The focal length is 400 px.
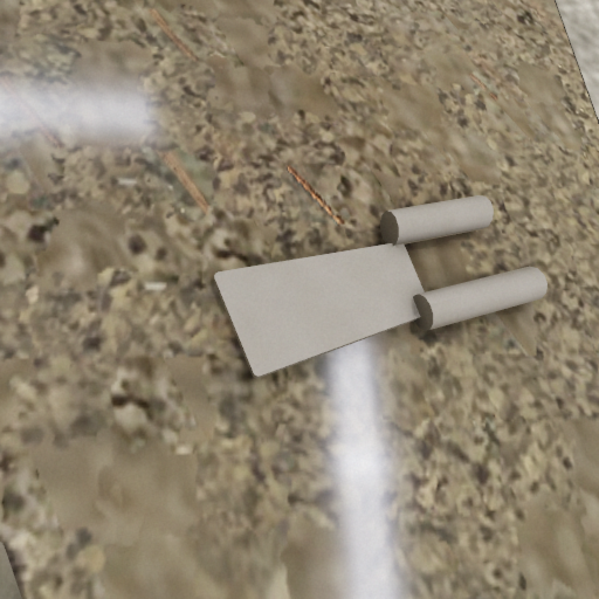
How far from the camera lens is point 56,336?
5.64 inches

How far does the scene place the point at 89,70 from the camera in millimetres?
183

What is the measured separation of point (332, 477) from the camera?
0.146 meters

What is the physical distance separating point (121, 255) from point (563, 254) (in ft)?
0.688

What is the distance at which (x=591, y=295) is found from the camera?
197 mm

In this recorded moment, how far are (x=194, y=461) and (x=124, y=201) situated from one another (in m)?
0.107

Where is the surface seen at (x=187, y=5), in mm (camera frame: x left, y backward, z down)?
(58, -208, -154)

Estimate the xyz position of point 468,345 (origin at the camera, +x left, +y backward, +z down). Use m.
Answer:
(-0.074, -0.174, 0.020)

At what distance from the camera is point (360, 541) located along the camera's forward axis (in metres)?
0.141

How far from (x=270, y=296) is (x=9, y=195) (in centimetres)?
11.0

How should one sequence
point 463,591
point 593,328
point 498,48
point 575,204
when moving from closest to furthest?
point 463,591
point 593,328
point 575,204
point 498,48

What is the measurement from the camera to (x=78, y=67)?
7.18 inches

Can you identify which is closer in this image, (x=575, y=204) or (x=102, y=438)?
(x=102, y=438)

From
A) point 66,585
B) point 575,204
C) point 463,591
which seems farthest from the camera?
point 575,204

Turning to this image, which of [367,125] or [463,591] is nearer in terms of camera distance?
[463,591]

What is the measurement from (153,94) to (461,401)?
19.5 cm

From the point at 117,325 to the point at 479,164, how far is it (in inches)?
7.60

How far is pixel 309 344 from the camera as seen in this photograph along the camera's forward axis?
154 millimetres

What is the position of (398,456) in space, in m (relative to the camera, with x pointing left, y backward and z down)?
(-0.038, -0.153, 0.061)

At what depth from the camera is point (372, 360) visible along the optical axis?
0.163 meters

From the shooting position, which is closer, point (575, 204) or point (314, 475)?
point (314, 475)

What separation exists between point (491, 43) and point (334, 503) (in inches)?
10.85

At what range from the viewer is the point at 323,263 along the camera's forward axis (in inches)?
6.54
